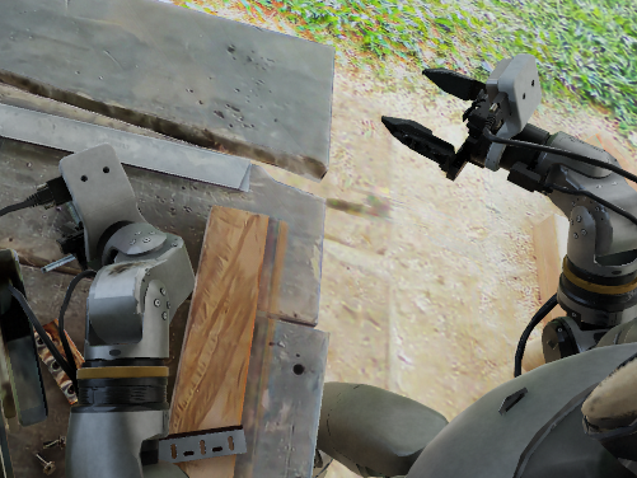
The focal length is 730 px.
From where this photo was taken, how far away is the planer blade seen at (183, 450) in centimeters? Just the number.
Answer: 63.7
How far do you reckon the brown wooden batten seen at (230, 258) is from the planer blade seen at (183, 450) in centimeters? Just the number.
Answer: 18.4
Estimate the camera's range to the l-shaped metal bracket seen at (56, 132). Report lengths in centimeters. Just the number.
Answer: 74.0
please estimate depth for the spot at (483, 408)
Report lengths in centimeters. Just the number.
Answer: 53.1
